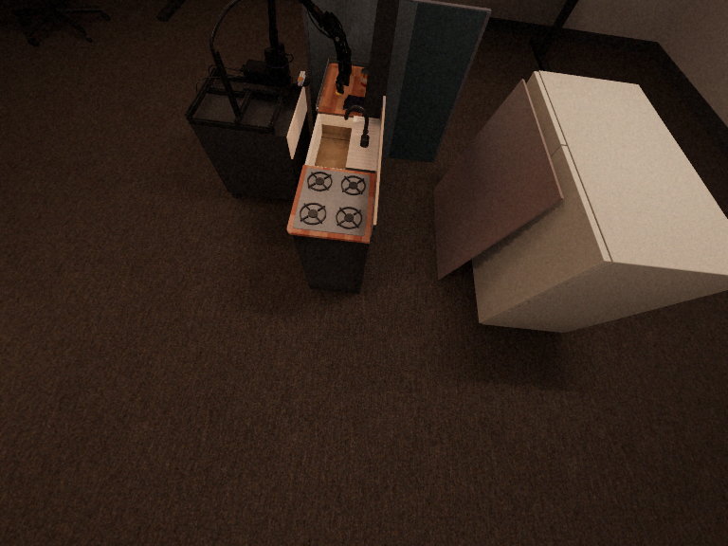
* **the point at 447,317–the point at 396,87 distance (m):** 1.28
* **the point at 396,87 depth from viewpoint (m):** 1.40
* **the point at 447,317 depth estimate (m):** 1.31
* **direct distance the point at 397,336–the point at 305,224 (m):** 0.72
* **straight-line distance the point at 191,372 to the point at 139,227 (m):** 0.88
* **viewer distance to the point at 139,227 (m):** 1.39
